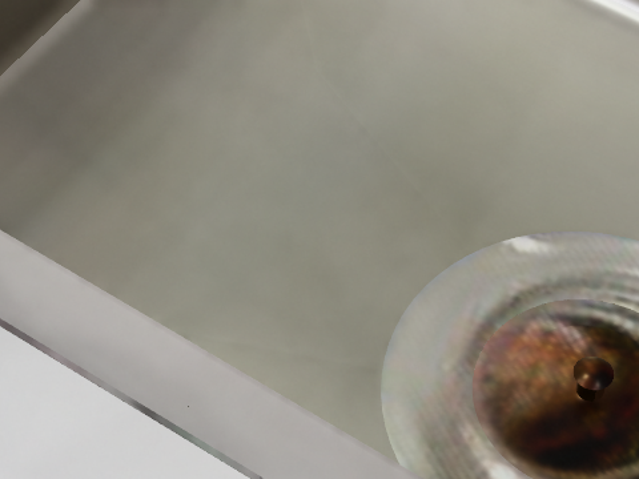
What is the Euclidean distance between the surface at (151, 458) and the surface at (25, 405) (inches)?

around 1.2 inches

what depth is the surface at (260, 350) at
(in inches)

around 28.3 inches

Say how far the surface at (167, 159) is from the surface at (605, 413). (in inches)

around 7.6 inches

